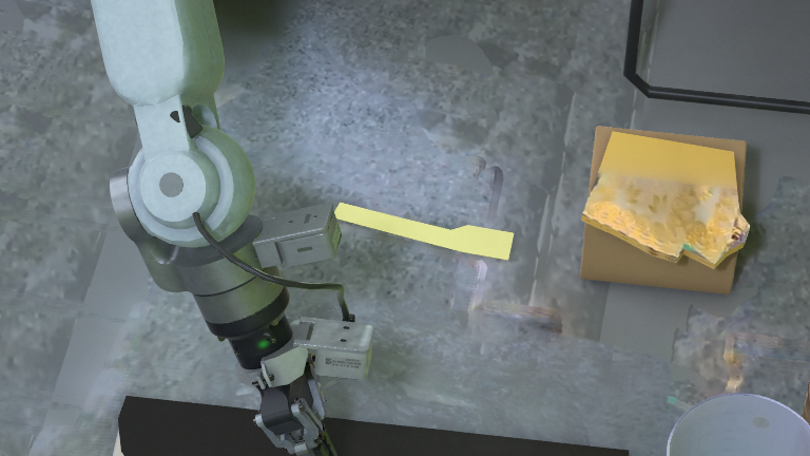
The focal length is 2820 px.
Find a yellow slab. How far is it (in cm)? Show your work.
Pixel: (667, 198)
Edge pixels: (592, 186), (740, 211)
Apparent size = √((740 - 592)² + (211 - 186)²) = 150 px
Physical size ≈ 13.0 cm
Distance = focal length · physical size / apparent size = 2820 · 13.0 / 150 = 244.4 cm
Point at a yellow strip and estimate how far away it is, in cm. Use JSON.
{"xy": [499, 247], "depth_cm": 253.6}
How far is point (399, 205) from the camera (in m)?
2.569
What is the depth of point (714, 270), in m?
2.483
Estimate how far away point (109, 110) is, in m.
2.635
